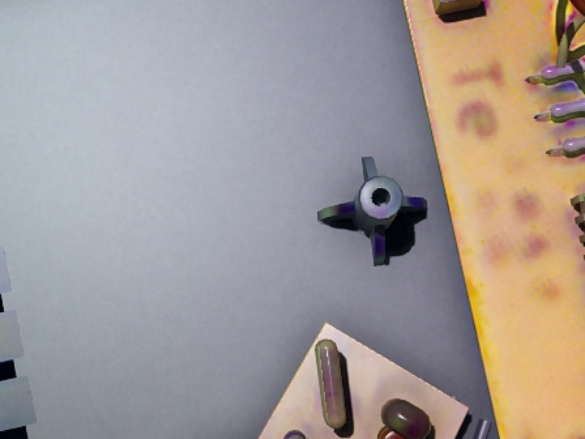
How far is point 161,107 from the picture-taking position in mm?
162

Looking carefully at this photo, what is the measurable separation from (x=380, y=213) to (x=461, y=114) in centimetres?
2.1

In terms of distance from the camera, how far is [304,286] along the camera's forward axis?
6.28 inches

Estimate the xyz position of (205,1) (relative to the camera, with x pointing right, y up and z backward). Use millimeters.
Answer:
(-12, 30, -164)

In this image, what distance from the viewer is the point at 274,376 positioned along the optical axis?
0.518 ft

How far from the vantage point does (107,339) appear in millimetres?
159

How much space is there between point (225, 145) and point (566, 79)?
1.84 inches

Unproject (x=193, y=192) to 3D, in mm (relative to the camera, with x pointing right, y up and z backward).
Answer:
(-13, 4, -161)

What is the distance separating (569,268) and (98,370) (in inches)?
2.52

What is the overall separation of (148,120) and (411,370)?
4.9 centimetres

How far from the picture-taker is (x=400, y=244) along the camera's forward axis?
0.160 meters

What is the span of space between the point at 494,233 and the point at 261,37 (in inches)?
1.64

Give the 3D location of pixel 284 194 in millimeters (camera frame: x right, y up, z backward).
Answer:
(-1, 3, -161)

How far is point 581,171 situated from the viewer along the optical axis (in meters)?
0.157

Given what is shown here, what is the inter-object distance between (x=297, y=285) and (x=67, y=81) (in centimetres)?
4.3

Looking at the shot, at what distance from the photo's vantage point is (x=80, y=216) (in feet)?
0.527

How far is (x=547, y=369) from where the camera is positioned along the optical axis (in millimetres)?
154

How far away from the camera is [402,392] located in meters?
0.152
